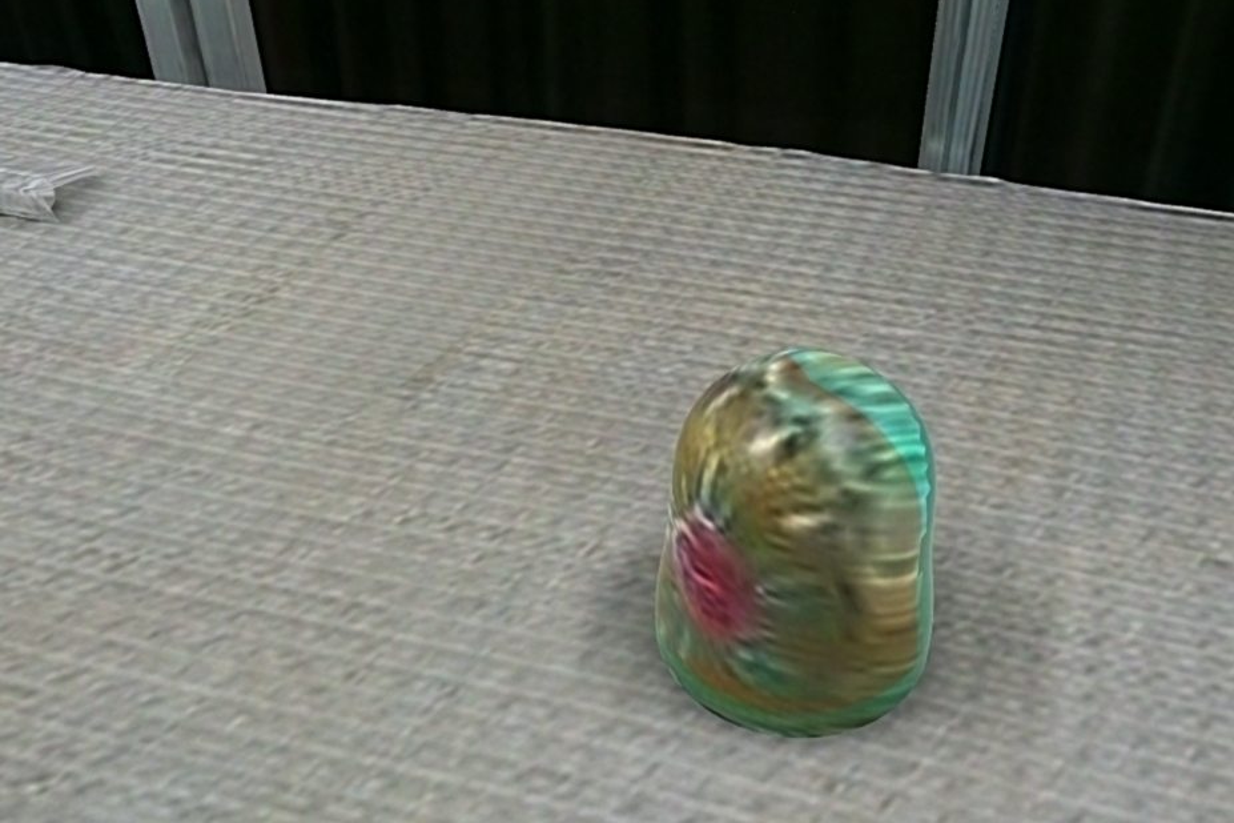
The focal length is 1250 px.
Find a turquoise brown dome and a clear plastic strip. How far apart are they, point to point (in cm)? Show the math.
Turquoise brown dome: pixel (818, 441), depth ≈ 23.2 cm
Clear plastic strip: pixel (37, 188), depth ≈ 41.9 cm
Offset in the image plane ≈ 24.9 cm
Depth offset = 41.9 - 23.2 = 18.7 cm
Total distance = √(offset in the image plane² + depth offset²) = √(24.9² + 18.7²) = 31.1 cm
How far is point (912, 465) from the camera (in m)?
0.238
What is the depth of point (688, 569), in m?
0.250
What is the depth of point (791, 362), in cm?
24.9
